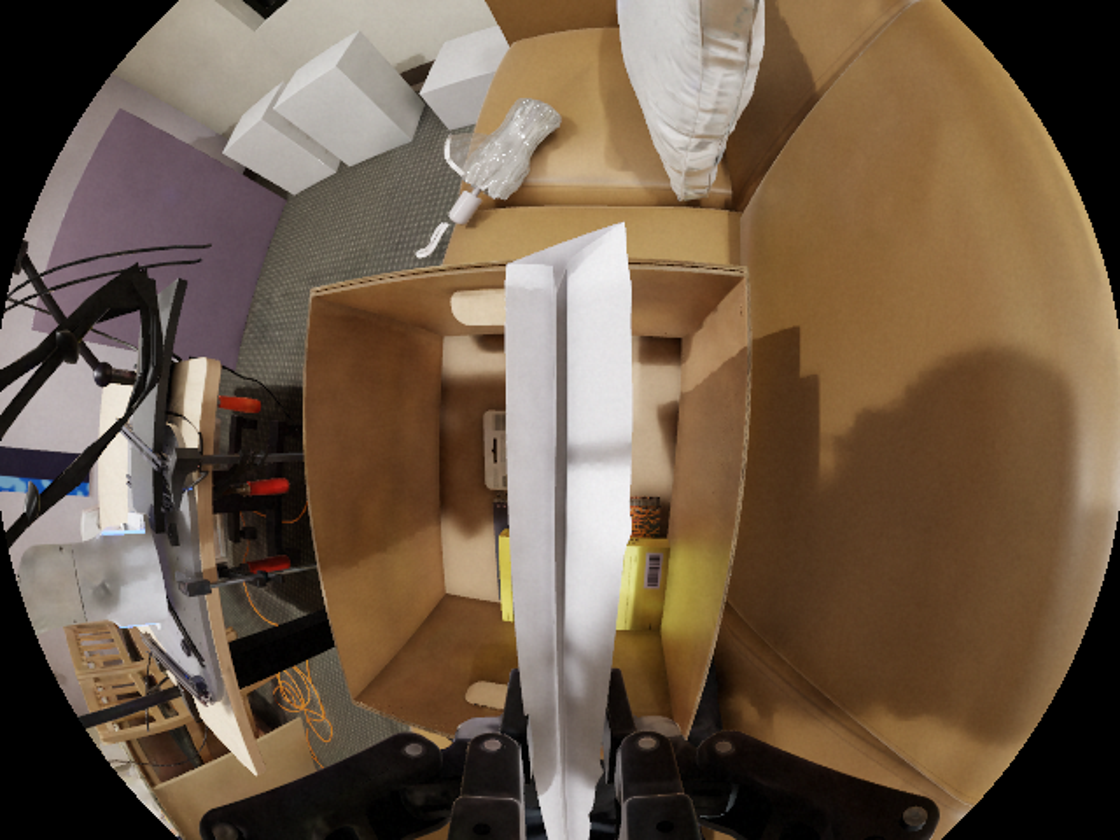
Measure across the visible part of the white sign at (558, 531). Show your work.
Physical size ~ 2.8 cm
Edge pixels: (509, 531), (631, 531)
Size in pixels = 631 - 509 = 122 px
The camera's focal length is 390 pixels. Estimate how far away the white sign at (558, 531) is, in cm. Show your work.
Distance = focal length * physical size / size in pixels = 390 * 2.8 / 122 = 9.0 cm
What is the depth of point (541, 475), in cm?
9.4
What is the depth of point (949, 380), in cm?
15.2
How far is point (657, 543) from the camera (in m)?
0.45
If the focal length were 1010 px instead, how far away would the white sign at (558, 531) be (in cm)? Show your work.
Distance = focal length * physical size / size in pixels = 1010 * 2.8 / 122 = 23.2 cm
